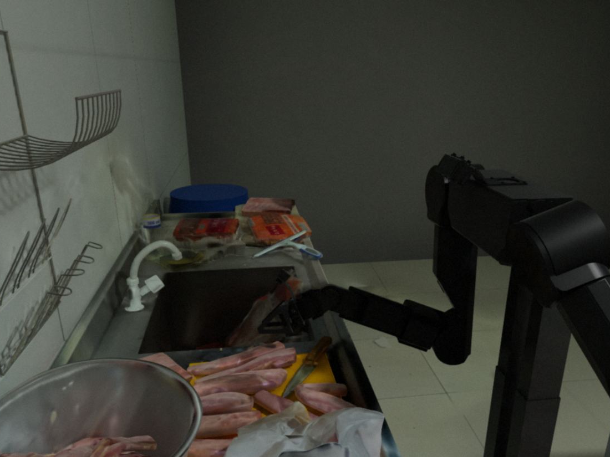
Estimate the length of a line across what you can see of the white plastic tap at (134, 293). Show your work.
Actual span ≈ 9.2 cm
Edges: (134, 279), (136, 311)
Span in the image = √((136 - 134)² + (311 - 279)²) = 32 px
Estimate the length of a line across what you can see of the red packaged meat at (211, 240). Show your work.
Actual span ≈ 24.8 cm
Edges: (172, 240), (240, 240)
Span in the image = 240 - 172 = 68 px
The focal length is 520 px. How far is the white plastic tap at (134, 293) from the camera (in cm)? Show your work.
Depth = focal length · actual span / span in the image = 520 · 9.2 / 32 = 149.5 cm
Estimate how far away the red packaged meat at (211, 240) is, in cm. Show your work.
Depth = focal length · actual span / span in the image = 520 · 24.8 / 68 = 189.6 cm
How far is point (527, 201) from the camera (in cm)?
83.6
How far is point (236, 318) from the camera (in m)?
1.834
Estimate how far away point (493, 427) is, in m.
1.220
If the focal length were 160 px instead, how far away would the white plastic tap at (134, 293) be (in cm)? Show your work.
Depth = focal length · actual span / span in the image = 160 · 9.2 / 32 = 46.0 cm
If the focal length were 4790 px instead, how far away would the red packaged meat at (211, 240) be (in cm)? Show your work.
Depth = focal length · actual span / span in the image = 4790 · 24.8 / 68 = 1746.9 cm
